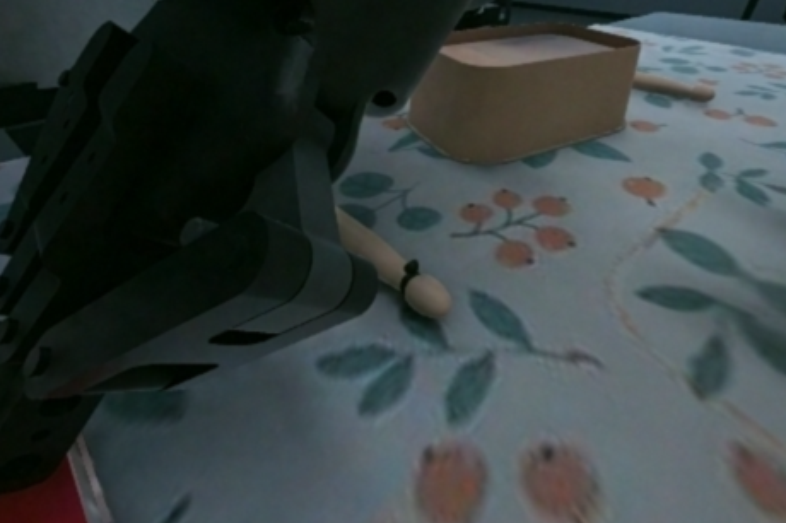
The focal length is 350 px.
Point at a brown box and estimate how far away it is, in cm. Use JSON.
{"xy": [467, 118], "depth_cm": 22.0}
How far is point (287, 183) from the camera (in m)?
0.058
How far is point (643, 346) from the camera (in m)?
0.131
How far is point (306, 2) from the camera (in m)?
0.063
